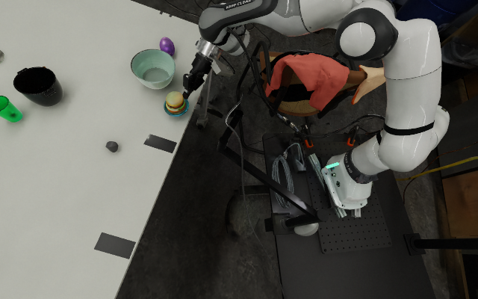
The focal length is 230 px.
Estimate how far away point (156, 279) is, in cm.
135.6
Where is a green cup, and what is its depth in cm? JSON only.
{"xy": [17, 115], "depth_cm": 77.1}
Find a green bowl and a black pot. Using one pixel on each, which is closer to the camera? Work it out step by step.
Green bowl: at (155, 68), depth ≈ 96.2 cm
Black pot: at (37, 86), depth ≈ 83.3 cm
Comparison: 83.3 < 96.2
Closer to the camera: black pot
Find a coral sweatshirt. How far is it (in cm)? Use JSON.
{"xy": [320, 74], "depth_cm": 93.3}
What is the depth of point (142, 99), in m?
0.91
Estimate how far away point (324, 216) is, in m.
0.63
